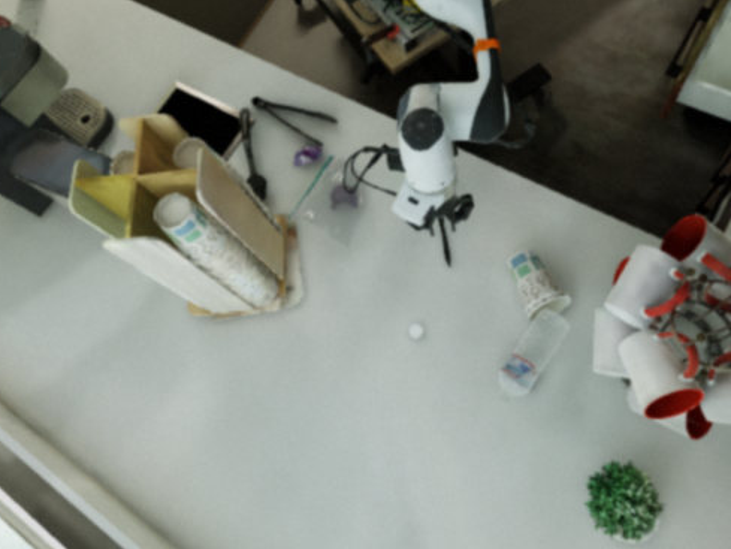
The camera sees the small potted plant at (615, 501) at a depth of 3.4 feet.
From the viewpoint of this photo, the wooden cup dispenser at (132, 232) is 3.0 feet away.
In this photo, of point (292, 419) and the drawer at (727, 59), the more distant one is the drawer at (727, 59).
